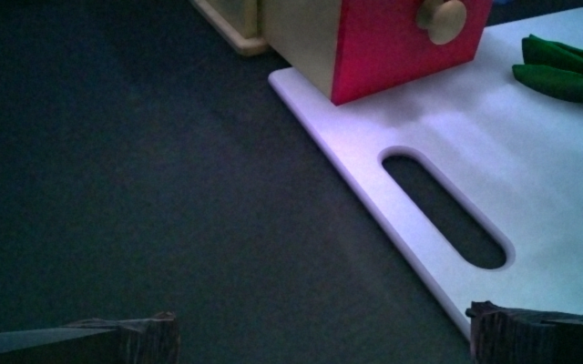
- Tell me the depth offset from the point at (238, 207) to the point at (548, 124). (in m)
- 0.047 metres
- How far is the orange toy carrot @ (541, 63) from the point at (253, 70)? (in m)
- 0.178 metres
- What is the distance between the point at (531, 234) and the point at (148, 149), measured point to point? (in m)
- 0.191 metres
